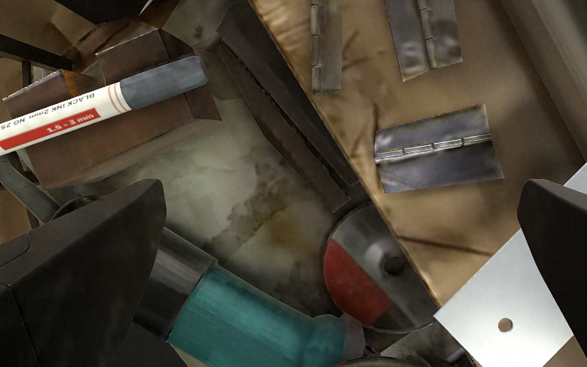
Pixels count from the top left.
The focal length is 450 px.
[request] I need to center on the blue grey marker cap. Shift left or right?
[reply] Confirmed: left.
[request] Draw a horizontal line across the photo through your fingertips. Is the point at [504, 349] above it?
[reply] No.
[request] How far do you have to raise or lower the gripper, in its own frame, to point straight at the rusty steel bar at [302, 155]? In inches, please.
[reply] It's 3 inches down.
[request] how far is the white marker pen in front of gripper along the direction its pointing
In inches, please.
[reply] 6 inches ahead.
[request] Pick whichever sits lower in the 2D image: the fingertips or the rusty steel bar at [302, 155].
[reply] The fingertips are lower in the 2D image.
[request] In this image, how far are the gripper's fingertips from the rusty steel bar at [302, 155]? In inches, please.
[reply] approx 8 inches
